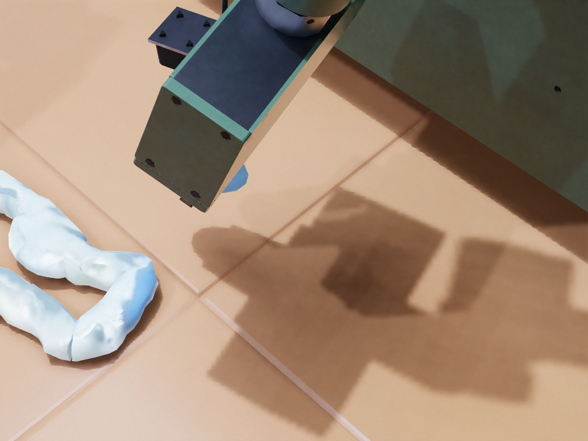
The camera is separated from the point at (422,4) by 26.8 inches.
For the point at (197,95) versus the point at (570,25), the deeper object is the point at (570,25).
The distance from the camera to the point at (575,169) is 26.5 inches.
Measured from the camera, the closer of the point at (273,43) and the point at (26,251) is the point at (273,43).
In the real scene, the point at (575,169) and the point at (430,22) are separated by 4.7 inches, point to point.
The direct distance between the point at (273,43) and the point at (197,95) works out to 1.9 inches.
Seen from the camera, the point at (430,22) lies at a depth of 27.0 inches.
